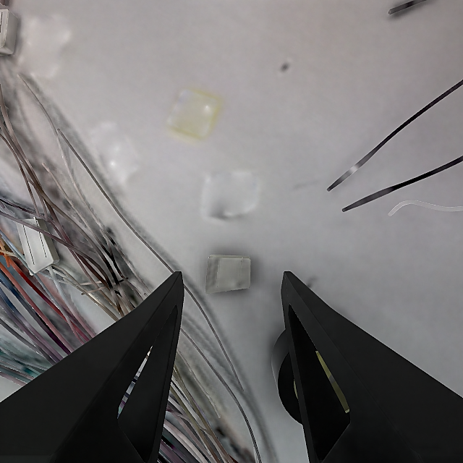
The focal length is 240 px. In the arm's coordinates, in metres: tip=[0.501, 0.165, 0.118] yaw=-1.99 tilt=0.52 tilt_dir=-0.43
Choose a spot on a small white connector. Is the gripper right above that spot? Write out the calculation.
Small white connector: at (229, 267)
Spot straight below the gripper: (232, 268)
Offset right in the image ≈ -0.001 m
Offset up in the image ≈ 0.001 m
Image right, in the arm's axes = (cos(yaw), sin(yaw)) = (cos(-1.99), sin(-1.99)) = (-0.407, -0.913)
Image up, in the arm's axes = (-sin(yaw), cos(yaw)) = (0.913, -0.407)
Move = offset right * image right + offset up * image up = -0.001 * (-0.407, -0.913) + 0.001 * (0.913, -0.407) = (0.001, 0.001) m
New position = tip + move = (0.501, 0.165) + (0.001, 0.001) = (0.502, 0.166) m
Length of the move = sqrt(0.001^2 + 0.001^2) = 0.001 m
Lined up (within 0.02 m)? 0.001 < 0.02, so yes
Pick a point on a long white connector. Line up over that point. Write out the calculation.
Long white connector: at (41, 257)
Spot straight below the gripper: (232, 268)
Offset right in the image ≈ -0.113 m
Offset up in the image ≈ 0.006 m
Image right, in the arm's axes = (cos(yaw), sin(yaw)) = (cos(-1.99), sin(-1.99)) = (-0.407, -0.913)
Image up, in the arm's axes = (-sin(yaw), cos(yaw)) = (0.913, -0.407)
Move = offset right * image right + offset up * image up = -0.113 * (-0.407, -0.913) + 0.006 * (0.913, -0.407) = (0.051, 0.101) m
New position = tip + move = (0.501, 0.165) + (0.051, 0.101) = (0.552, 0.266) m
Length of the move = sqrt(0.051^2 + 0.101^2) = 0.113 m
Already lined up (within 0.02 m)? 0.113 >= 0.02, so no
